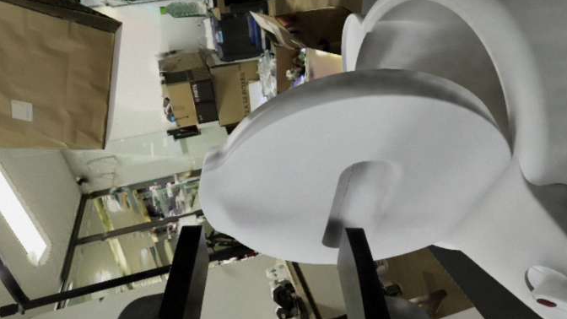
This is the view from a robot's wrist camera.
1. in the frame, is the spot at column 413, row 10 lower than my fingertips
no
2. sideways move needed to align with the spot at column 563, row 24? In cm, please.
right: 8.8 cm
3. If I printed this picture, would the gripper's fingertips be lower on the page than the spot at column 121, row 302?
no
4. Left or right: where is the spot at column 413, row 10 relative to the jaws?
right
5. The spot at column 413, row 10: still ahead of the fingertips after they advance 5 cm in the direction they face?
yes
